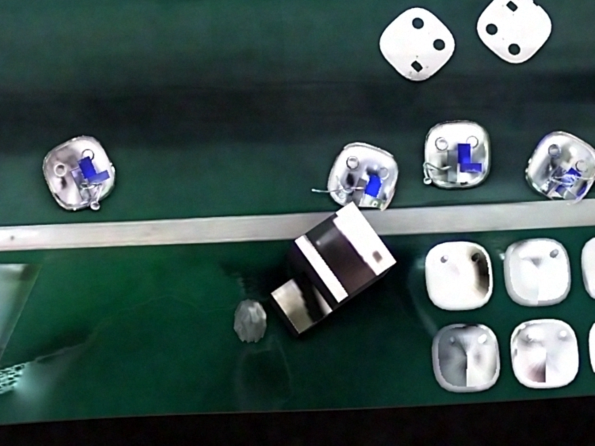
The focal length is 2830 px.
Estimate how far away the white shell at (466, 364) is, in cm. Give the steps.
Real size ≈ 11.2 cm
Opposite edges: (463, 323), (468, 391)
Size in pixels = sqrt((468 - 463)^2 + (391 - 323)^2) = 68 px
Depth = focal length * real size / size in pixels = 2830 * 11.2 / 68 = 466.1 cm
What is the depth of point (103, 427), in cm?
528.7
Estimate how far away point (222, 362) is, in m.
4.573
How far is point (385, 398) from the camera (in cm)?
458.2
